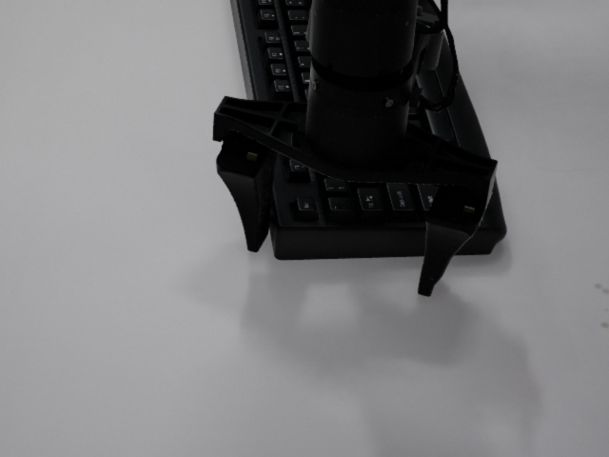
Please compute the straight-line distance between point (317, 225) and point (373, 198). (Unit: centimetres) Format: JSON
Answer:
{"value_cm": 4.1}
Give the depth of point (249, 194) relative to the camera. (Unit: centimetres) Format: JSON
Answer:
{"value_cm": 108.6}
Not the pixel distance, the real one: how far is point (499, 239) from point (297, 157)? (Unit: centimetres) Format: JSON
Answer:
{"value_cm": 15.4}
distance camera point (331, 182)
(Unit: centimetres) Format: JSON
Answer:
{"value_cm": 113.3}
